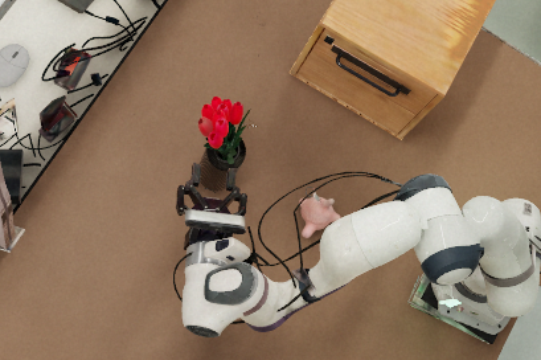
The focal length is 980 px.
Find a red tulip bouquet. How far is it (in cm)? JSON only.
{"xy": [212, 125], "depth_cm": 215.1}
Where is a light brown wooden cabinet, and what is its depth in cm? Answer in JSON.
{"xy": [429, 3], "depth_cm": 230.0}
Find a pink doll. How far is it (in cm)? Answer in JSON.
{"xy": [316, 220], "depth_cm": 236.8}
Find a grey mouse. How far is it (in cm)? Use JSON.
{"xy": [17, 57], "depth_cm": 242.2}
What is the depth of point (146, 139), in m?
2.433
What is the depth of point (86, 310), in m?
2.278
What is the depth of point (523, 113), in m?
2.624
